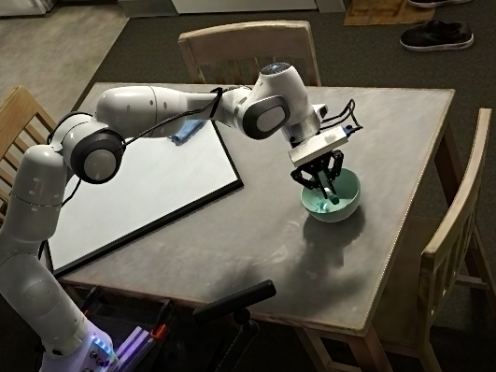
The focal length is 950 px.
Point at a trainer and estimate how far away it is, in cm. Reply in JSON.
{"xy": [441, 36], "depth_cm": 366.1}
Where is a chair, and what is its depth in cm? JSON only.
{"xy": [425, 237], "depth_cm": 258.6}
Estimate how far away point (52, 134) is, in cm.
203.4
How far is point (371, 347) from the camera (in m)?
2.23
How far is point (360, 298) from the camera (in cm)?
215.8
